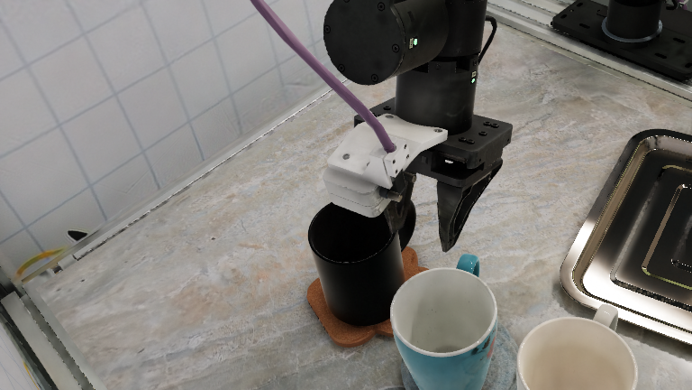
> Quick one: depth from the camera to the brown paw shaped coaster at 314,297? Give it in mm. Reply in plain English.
714 millimeters.
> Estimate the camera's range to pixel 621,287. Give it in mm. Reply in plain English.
Pixel 621,287 sits about 673 millimeters away.
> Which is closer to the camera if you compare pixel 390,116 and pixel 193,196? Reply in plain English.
The nearer one is pixel 390,116.
